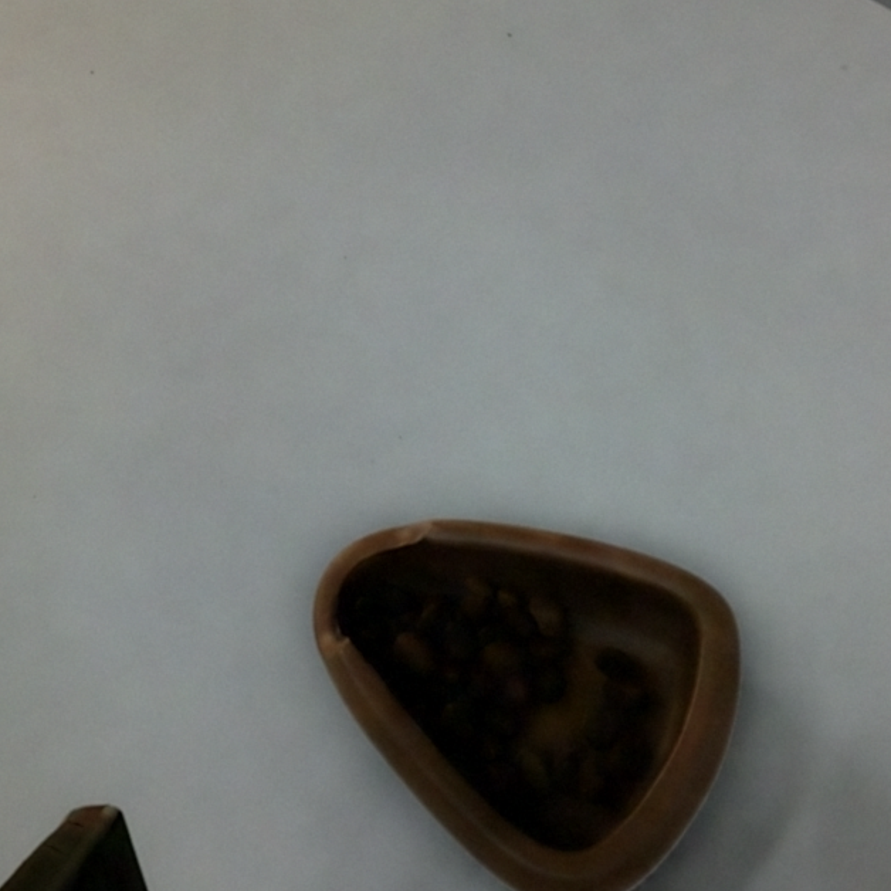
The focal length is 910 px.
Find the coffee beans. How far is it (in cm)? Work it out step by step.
Pixel: (623, 695)
Edges: (586, 739), (637, 682)
Size in pixels = √((637 − 586)² + (739 − 682)²) = 76 px
Actual size ≈ 1.7 cm
Distance from the camera = focal length × actual size ÷ size in pixels = 910 × 1.7 ÷ 76 = 20.4 cm
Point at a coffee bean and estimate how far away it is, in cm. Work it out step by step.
Pixel: (624, 755)
Edges: (552, 784), (639, 764)
Size in pixels = √((639 − 552)² + (784 − 764)²) = 89 px
Actual size ≈ 2.0 cm
Distance from the camera = focal length × actual size ÷ size in pixels = 910 × 2.0 ÷ 89 = 20.4 cm
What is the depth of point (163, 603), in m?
0.224
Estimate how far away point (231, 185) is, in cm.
29.2
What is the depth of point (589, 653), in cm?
21.4
